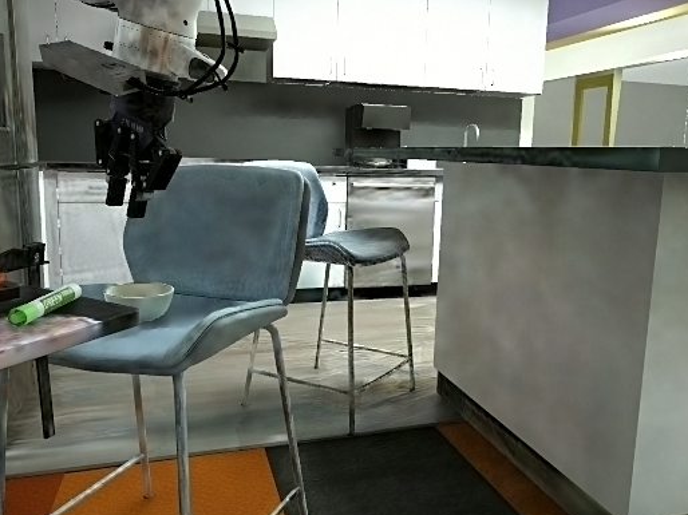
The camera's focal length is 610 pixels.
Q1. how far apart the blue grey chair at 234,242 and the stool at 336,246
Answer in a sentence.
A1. From the blue grey chair at 234,242 to the stool at 336,246 it is 0.60 m.

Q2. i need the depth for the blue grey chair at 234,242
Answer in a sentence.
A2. The camera is separated from the blue grey chair at 234,242 by 1.43 m.

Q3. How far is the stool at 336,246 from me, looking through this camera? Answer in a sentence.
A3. The stool at 336,246 sits 1.99 m from the camera.

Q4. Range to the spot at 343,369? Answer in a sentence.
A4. The spot at 343,369 has a depth from the camera of 2.68 m.

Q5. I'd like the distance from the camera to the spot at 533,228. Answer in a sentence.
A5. The z-distance from the camera to the spot at 533,228 is 1.71 m.

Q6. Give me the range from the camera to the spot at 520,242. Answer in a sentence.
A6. The depth of the spot at 520,242 is 1.78 m.

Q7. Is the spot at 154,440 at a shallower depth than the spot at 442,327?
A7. yes

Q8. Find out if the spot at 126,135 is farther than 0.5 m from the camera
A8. yes

